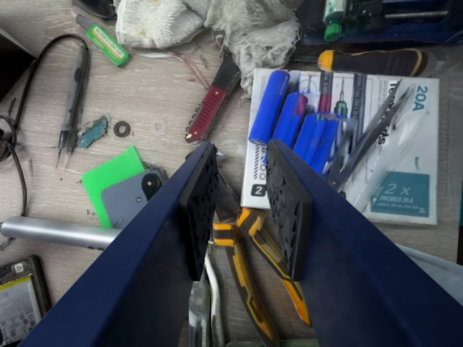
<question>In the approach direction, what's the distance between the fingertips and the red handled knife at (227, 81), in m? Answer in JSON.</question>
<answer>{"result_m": 0.132}</answer>
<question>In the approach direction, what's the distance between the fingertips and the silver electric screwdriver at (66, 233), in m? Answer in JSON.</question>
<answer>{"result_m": 0.054}</answer>
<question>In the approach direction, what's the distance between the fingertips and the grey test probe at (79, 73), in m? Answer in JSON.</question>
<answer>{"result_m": 0.149}</answer>
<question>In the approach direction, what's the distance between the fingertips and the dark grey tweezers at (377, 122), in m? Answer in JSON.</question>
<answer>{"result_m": 0.092}</answer>
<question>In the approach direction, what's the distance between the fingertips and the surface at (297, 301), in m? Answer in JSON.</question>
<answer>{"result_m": 0.026}</answer>
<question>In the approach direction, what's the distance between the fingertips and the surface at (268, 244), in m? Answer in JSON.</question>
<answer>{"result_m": 0.047}</answer>
